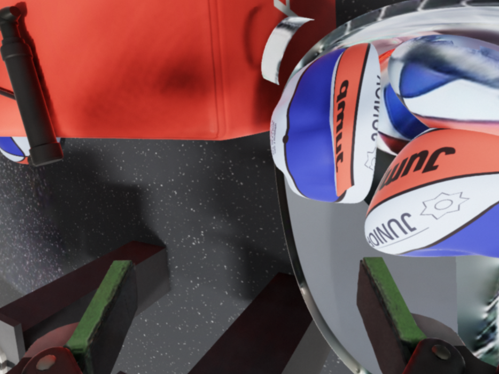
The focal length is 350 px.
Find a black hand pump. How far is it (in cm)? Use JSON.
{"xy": [41, 134], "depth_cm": 46.2}
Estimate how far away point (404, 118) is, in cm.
43.7
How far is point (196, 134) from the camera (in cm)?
37.4
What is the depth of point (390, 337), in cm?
10.6
